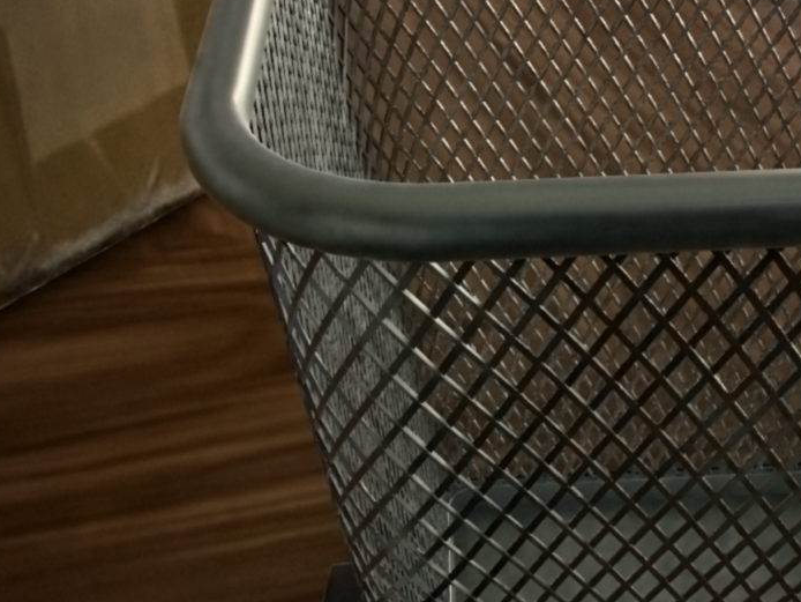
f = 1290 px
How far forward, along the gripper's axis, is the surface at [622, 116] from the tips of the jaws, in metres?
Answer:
approximately 0.17 metres
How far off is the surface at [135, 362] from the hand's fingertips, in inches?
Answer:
approximately 5 inches
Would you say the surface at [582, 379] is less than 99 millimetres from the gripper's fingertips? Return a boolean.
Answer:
true
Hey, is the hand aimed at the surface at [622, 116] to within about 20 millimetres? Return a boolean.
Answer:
false
